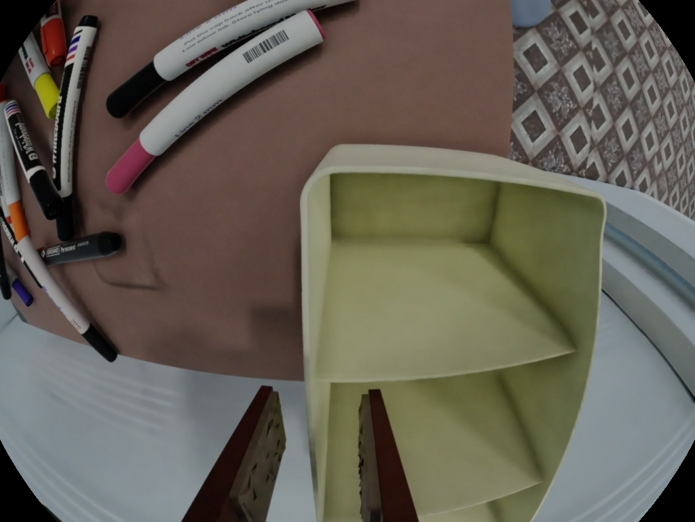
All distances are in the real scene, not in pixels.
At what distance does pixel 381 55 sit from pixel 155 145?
0.108 meters

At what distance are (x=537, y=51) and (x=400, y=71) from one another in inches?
42.90

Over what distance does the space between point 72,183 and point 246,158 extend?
0.141m

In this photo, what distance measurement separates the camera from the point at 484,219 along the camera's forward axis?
126 mm

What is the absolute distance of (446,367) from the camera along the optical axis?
0.065 m

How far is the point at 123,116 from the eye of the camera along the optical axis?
0.088m

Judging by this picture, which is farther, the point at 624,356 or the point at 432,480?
the point at 624,356

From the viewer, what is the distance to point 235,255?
13.8 cm

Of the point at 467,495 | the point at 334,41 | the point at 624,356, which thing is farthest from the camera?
the point at 624,356

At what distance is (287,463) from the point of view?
0.169m

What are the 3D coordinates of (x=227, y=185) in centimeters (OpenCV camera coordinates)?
(-5.9, -3.7, 11.9)

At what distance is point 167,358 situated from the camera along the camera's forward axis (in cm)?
18.5

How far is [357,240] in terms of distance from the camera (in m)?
0.131

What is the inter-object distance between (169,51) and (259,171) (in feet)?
0.241

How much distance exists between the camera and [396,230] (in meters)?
0.129

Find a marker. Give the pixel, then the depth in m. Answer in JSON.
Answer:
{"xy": [265, 45], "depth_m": 0.076}

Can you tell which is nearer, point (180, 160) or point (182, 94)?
point (182, 94)

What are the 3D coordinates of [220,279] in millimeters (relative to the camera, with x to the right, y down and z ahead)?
(-74, 11, 145)
